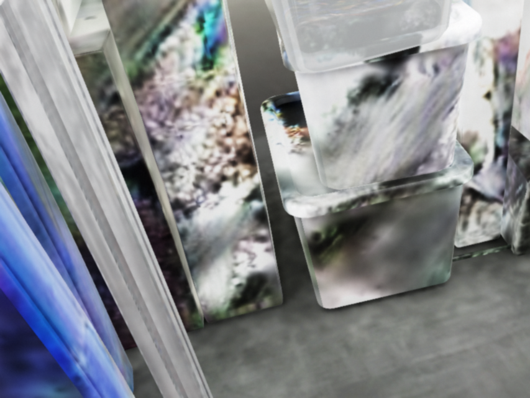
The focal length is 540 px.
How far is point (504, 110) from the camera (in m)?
0.945
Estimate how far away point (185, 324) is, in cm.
101.0
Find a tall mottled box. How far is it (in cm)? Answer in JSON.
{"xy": [237, 280], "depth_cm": 98.4}
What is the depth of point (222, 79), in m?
0.757
